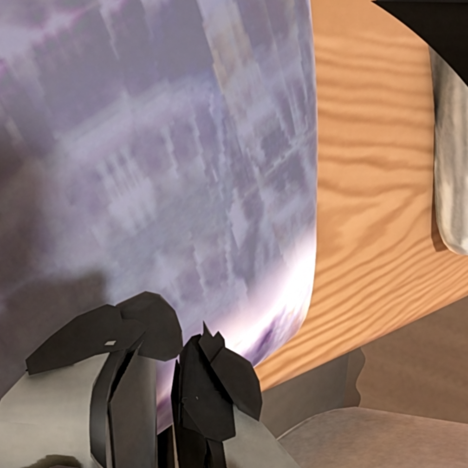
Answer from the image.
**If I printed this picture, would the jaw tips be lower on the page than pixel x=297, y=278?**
yes

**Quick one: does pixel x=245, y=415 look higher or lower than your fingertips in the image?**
lower

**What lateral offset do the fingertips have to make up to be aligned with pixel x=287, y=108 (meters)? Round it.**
right by 0.04

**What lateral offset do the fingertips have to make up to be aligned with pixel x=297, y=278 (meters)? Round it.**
right by 0.05

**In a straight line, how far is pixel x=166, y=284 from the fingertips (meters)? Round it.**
0.04

